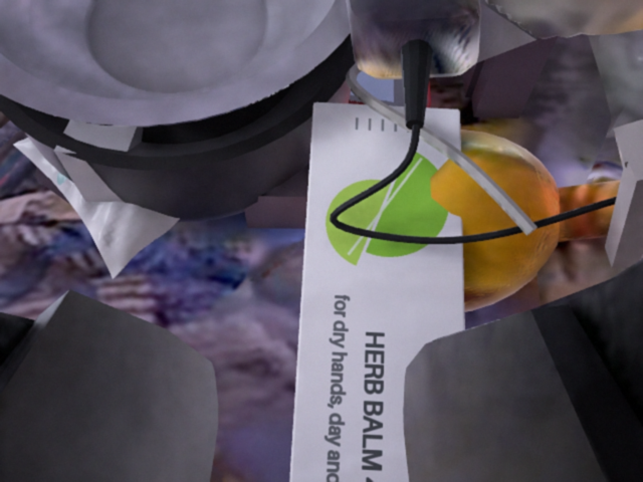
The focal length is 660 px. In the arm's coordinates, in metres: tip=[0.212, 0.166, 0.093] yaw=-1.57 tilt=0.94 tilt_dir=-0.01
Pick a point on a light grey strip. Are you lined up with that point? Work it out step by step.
Light grey strip: pixel (476, 175)
Going straight down, the gripper lands at: (305, 446)
Gap right in the picture ~ 0.046 m
Gap up in the picture ~ 0.070 m
Picture right, in the arm's axes = (cos(yaw), sin(yaw)) = (cos(-1.57), sin(-1.57)) = (0.001, -1.000)
Picture up, in the arm's axes = (-sin(yaw), cos(yaw)) = (1.000, 0.001)
Move = gap right * picture right + gap up * picture up = 0.046 * (0.001, -1.000) + 0.070 * (1.000, 0.001) = (0.070, -0.046) m
New position = tip + move = (0.212, 0.166) + (0.070, -0.046) = (0.282, 0.120) m
Distance to move = sqrt(0.070**2 + (-0.046)**2) = 0.084 m
Lined up (within 0.02 m)? 0.084 >= 0.02, so no
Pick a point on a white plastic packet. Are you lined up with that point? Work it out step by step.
White plastic packet: pixel (94, 202)
Going straight down, the gripper lands at: (305, 446)
Gap right in the picture ~ -0.078 m
Gap up in the picture ~ 0.091 m
Picture right, in the arm's axes = (cos(yaw), sin(yaw)) = (cos(-1.57), sin(-1.57)) = (0.001, -1.000)
Picture up, in the arm's axes = (-sin(yaw), cos(yaw)) = (1.000, 0.001)
Move = gap right * picture right + gap up * picture up = -0.078 * (0.001, -1.000) + 0.091 * (1.000, 0.001) = (0.091, 0.078) m
New position = tip + move = (0.212, 0.166) + (0.091, 0.078) = (0.303, 0.244) m
Distance to move = sqrt(0.091**2 + 0.078**2) = 0.120 m
Lined up (within 0.02 m)? 0.120 >= 0.02, so no
